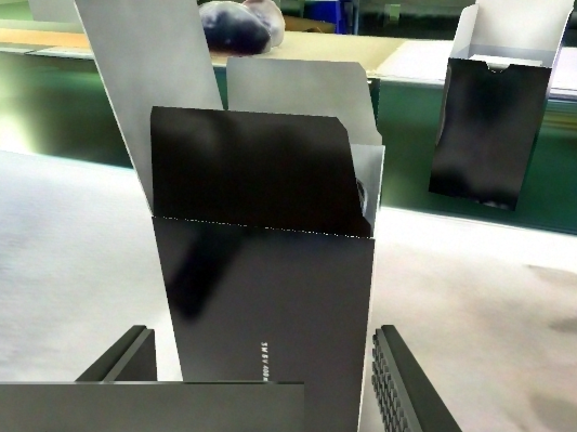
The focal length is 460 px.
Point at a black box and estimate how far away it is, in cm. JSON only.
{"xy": [516, 100], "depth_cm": 33.9}
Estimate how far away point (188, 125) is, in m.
0.13
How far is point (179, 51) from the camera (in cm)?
16.2
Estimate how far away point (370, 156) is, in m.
0.19
